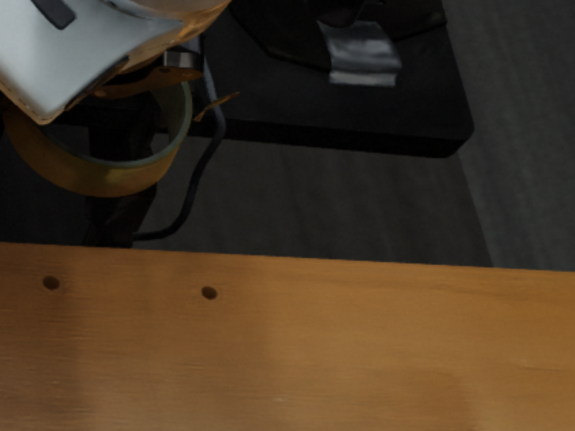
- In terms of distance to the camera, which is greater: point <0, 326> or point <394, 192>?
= point <394, 192>
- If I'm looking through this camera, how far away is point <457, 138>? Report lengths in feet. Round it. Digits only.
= 5
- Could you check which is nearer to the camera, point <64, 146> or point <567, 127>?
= point <64, 146>
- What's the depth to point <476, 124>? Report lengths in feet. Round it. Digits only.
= 9
